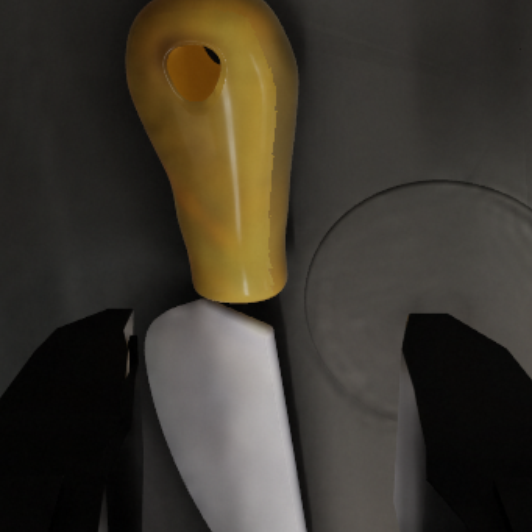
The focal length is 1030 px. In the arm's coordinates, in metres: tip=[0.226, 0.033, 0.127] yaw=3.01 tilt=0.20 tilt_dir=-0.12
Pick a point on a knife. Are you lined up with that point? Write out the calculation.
Knife: pixel (208, 130)
Where the gripper would land: (321, 231)
Offset right in the picture ~ -0.015 m
Offset up in the picture ~ 0.025 m
Picture right, in the arm's axes = (cos(yaw), sin(yaw)) = (cos(3.01), sin(3.01)) = (-0.991, 0.131)
Picture up, in the arm's axes = (-sin(yaw), cos(yaw)) = (-0.131, -0.991)
Move = offset right * picture right + offset up * picture up = -0.015 * (-0.991, 0.131) + 0.025 * (-0.131, -0.991) = (0.012, -0.027) m
Goal = tip + move = (0.226, 0.033) + (0.012, -0.027) = (0.238, 0.006) m
Length of the move = sqrt(0.012**2 + (-0.027)**2) = 0.030 m
Lined up (within 0.02 m)? 0.030 >= 0.02, so no
